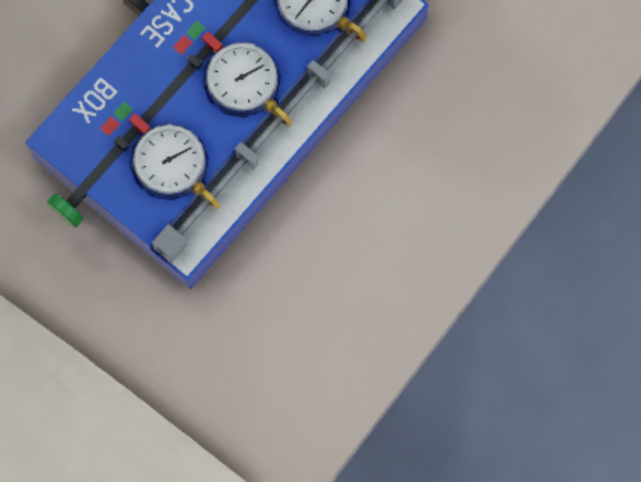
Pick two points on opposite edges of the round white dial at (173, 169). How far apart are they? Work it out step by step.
Physical size ≈ 4.8 cm
Endpoints: (167, 198), (183, 126)
Size in pixels = √((183 - 167)² + (198 - 126)²) = 74 px
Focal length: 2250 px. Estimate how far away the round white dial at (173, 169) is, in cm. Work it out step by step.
Depth = focal length × physical size / size in pixels = 2250 × 4.8 / 74 = 145.9 cm
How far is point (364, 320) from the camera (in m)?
1.480
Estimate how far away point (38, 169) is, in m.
1.499
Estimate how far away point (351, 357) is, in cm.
147.4
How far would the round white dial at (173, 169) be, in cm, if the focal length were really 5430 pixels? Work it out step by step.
Depth = focal length × physical size / size in pixels = 5430 × 4.8 / 74 = 352.2 cm
